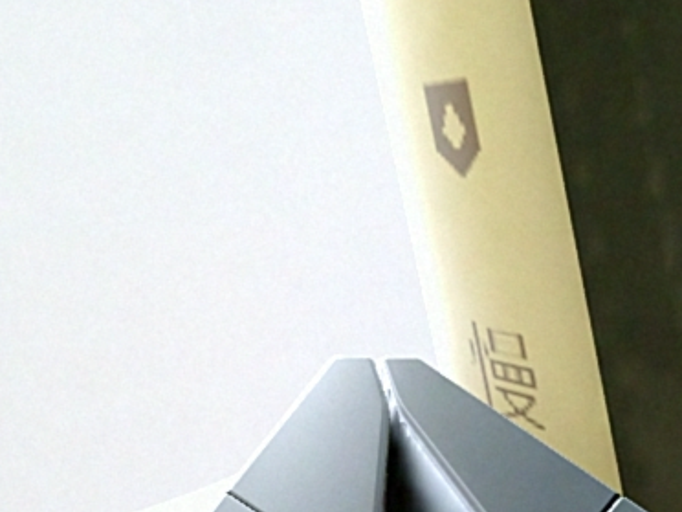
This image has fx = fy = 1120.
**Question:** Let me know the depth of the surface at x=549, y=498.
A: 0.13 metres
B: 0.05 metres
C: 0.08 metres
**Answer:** C: 0.08 metres

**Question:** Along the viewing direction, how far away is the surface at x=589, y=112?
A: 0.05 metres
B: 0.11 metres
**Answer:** B: 0.11 metres

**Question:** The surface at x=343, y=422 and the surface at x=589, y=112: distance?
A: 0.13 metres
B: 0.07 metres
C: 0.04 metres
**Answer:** C: 0.04 metres

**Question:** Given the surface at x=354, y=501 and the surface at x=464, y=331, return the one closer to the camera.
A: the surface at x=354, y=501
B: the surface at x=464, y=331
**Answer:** A: the surface at x=354, y=501

